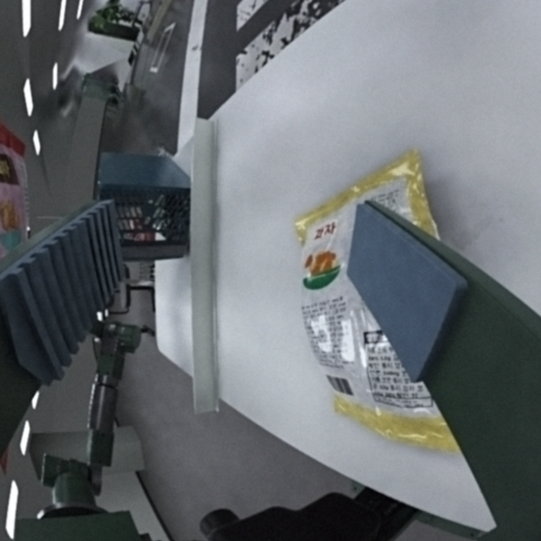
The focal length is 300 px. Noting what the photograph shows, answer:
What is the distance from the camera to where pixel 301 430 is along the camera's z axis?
1.172 ft

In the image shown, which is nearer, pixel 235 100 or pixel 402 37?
pixel 402 37

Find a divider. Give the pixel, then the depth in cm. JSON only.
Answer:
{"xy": [201, 311], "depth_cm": 54.1}

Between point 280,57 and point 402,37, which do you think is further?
point 280,57

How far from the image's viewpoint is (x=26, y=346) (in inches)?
1.49

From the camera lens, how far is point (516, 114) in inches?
6.00

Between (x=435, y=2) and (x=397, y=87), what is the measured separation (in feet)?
0.360

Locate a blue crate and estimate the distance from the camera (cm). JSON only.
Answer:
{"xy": [145, 175], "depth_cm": 58.4}

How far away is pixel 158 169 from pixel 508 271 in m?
0.699

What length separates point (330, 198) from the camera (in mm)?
321

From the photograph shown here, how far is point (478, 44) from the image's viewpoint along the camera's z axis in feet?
0.525

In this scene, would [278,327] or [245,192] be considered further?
[245,192]

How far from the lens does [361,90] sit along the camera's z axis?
27.1 centimetres

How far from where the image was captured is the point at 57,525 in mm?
255

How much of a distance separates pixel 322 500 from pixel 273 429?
15.78 inches

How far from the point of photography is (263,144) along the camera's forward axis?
1.381 ft

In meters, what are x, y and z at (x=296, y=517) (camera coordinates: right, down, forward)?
(0.072, 0.556, 0.511)

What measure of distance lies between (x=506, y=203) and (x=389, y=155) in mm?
121

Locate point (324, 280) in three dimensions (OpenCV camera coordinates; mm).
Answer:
(48, 9, 261)
